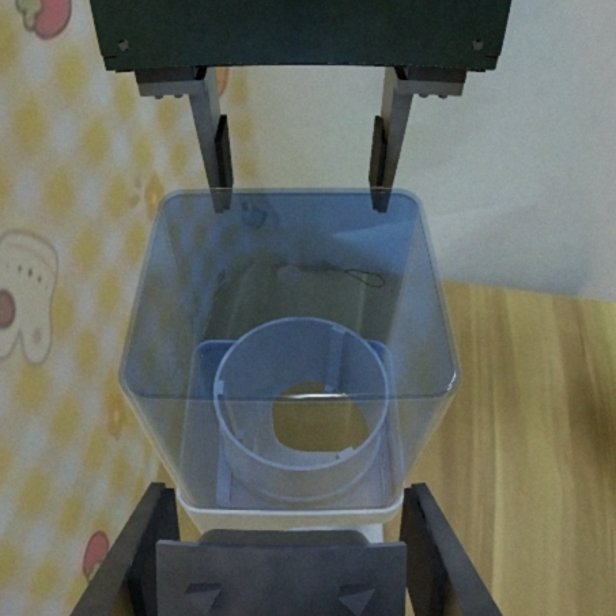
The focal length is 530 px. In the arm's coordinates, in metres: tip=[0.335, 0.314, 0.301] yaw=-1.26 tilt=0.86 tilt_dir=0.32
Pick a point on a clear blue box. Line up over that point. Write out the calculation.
Clear blue box: pixel (238, 284)
Where the gripper would land: (292, 607)
Offset right in the image ≈ -0.017 m
Offset up in the image ≈ 0.077 m
Image right, in the arm's axes = (cos(yaw), sin(yaw)) = (cos(-1.26), sin(-1.26)) = (0.306, -0.952)
Image up, in the arm's axes = (-sin(yaw), cos(yaw)) = (0.952, 0.306)
Move = offset right × image right + offset up × image up = -0.017 × (0.306, -0.952) + 0.077 × (0.952, 0.306) = (0.068, 0.040) m
Goal = tip + move = (0.335, 0.314) + (0.068, 0.040) = (0.403, 0.354) m
Length of the move = √(0.068² + 0.040²) = 0.079 m
Lined up to begin with (within 0.02 m)? 0.079 ≥ 0.02, so no
